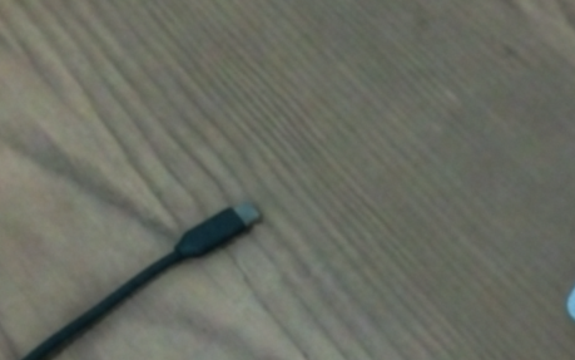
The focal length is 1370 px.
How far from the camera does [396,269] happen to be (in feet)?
1.66

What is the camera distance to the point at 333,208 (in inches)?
20.40

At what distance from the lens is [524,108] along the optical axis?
0.55m

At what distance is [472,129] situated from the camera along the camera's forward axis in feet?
1.79

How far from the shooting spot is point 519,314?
0.50m

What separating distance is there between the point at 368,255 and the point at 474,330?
47mm

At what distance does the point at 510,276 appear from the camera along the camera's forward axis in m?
0.51

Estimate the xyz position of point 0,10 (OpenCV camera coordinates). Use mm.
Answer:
(-117, -69, 553)

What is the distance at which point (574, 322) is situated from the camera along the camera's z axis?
1.648 ft

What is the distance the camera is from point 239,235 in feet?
1.67

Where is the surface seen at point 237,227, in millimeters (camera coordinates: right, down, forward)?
(-18, 17, 502)
